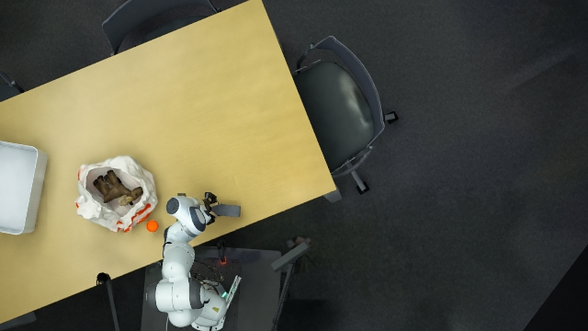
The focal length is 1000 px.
- Where along the depth axis is the point at <543, 187>, counting from the camera?
- 5.24 m
- which one is more distant the point at <83, 84> or the point at <445, 207>
- the point at <445, 207>
- From this vantage point, how far off is the brown plush moose @ <116, 189>?
- 4.32 m
- Can you tell me whether the point at <531, 67> or the chair @ <338, 123> is closer to the camera?
- the chair @ <338, 123>
- Q: distance between the chair @ <338, 123> and the point at <531, 67>?
- 1.31 m
- Camera-to-point at <57, 325> range?
- 5.38 m
- How far is it from the brown plush moose @ <116, 189> over to the point at <72, 167>?
- 0.25 m
